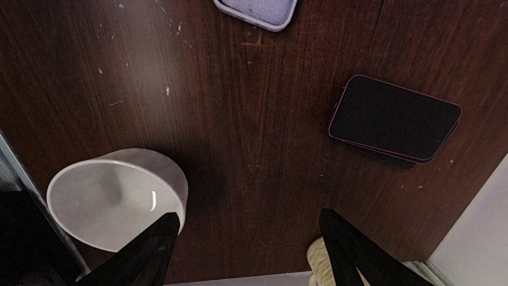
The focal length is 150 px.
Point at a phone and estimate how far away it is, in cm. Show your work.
Pixel: (399, 110)
Edges: (384, 150), (403, 87)
Apparent size = √((403 - 384)² + (150 - 87)²) = 66 px
Physical size ≈ 7.2 cm
Depth = focal length · physical size / apparent size = 150 · 7.2 / 66 = 16.4 cm
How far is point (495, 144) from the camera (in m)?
0.243
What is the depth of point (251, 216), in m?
0.253
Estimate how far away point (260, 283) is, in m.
0.366
